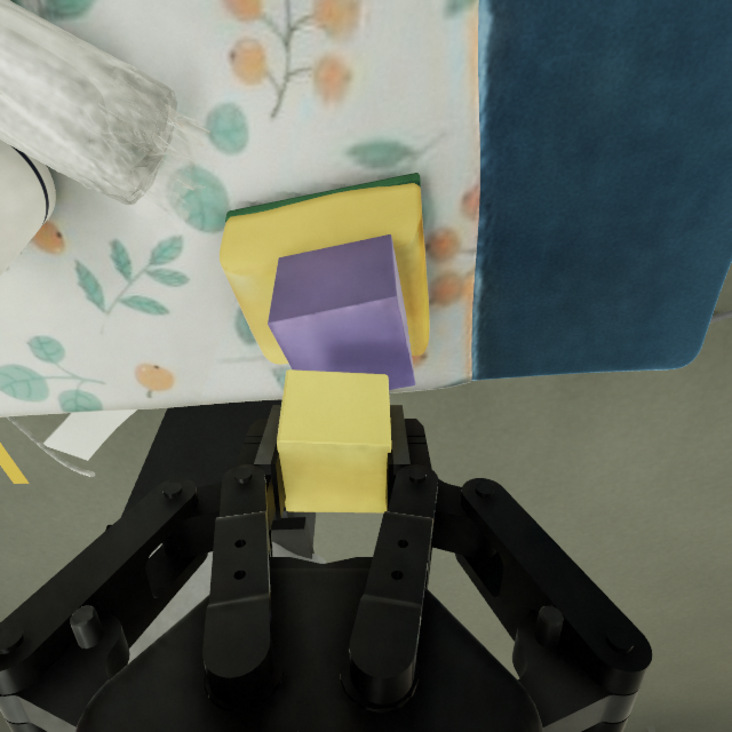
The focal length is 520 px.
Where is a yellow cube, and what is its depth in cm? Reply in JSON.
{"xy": [324, 472], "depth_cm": 16.5}
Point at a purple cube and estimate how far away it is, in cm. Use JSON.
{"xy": [368, 327], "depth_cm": 20.9}
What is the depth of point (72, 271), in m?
0.29
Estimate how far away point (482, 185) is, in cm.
25.7
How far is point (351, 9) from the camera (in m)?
0.21
